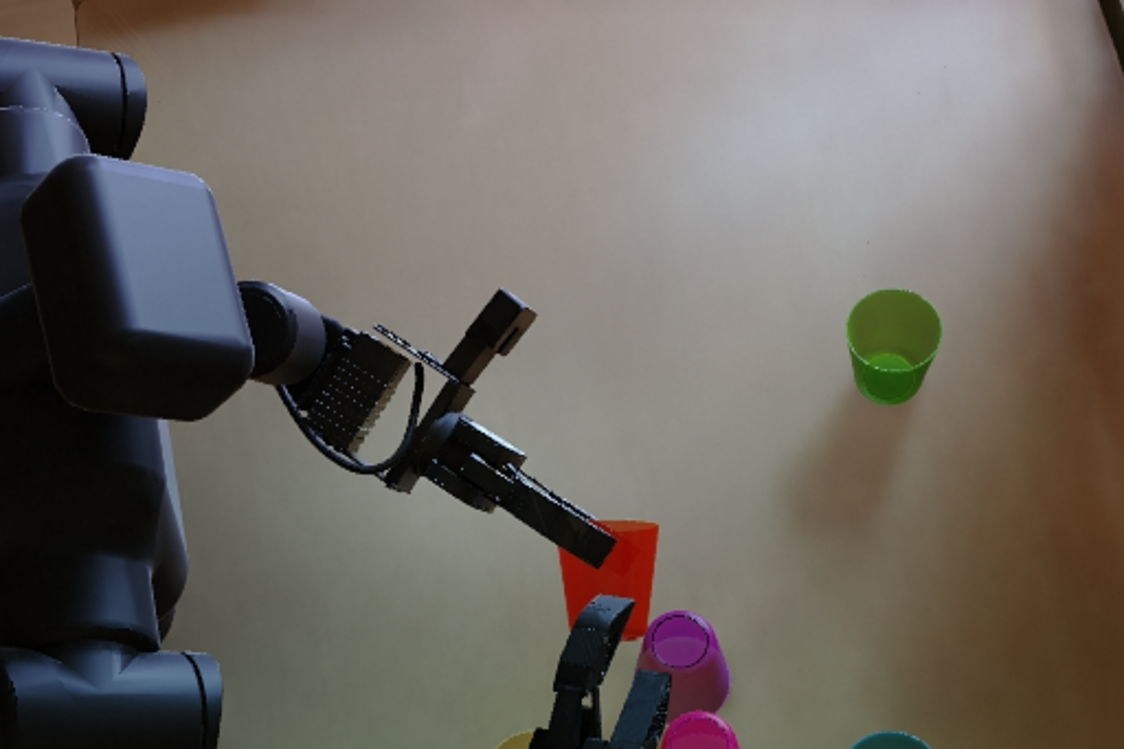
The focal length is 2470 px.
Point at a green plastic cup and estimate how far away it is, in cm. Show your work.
Pixel: (879, 321)
Endpoints: (893, 288), (893, 403)
Span in pixels = 403 - 288 = 115 px
Physical span ≈ 9.7 cm
Depth = focal length * physical span / span in pixels = 2470 * 9.7 / 115 = 208.3 cm
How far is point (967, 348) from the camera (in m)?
2.095
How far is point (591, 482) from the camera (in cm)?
207.8
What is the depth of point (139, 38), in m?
2.327
